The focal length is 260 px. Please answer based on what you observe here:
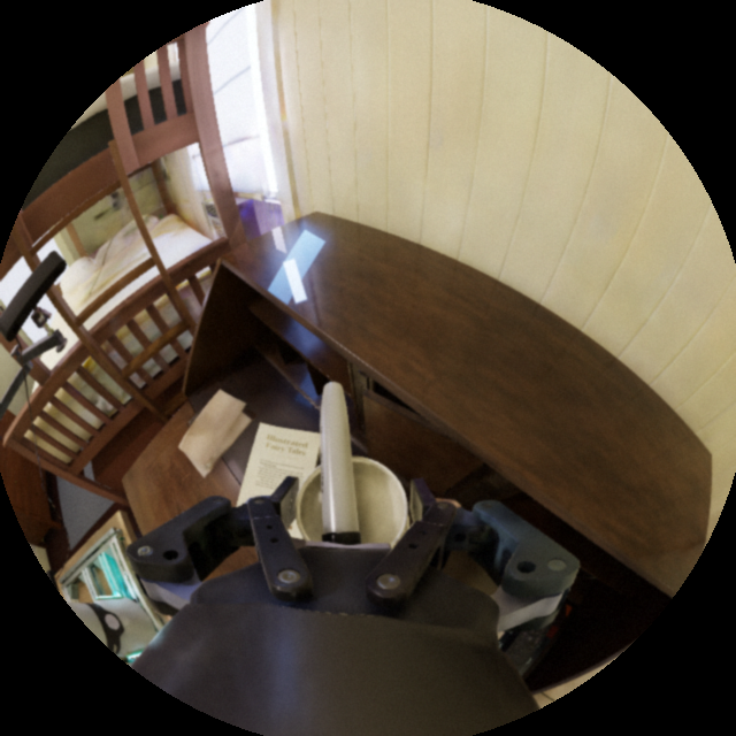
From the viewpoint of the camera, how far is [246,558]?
14.01 inches

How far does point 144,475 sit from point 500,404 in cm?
75.6

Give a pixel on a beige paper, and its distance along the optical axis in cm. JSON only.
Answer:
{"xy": [208, 442], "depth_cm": 47.3}

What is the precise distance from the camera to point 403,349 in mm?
288

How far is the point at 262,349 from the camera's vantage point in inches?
24.73

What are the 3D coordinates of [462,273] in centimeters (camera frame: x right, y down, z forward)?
(15.0, -15.0, 38.0)

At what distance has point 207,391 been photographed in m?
0.56

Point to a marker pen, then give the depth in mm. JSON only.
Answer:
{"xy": [331, 419], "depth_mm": 137}

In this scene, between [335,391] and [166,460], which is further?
[166,460]

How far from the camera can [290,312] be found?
0.34 m

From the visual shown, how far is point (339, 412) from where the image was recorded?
0.14m

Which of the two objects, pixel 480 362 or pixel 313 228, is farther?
pixel 313 228

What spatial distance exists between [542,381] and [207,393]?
661 mm

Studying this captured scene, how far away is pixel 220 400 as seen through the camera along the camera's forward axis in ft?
1.74

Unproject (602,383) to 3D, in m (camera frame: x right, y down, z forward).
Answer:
(0.308, 0.020, 0.250)

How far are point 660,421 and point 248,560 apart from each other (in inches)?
28.06

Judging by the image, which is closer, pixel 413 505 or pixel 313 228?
pixel 413 505

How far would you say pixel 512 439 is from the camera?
219 millimetres

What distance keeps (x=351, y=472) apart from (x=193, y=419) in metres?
0.56
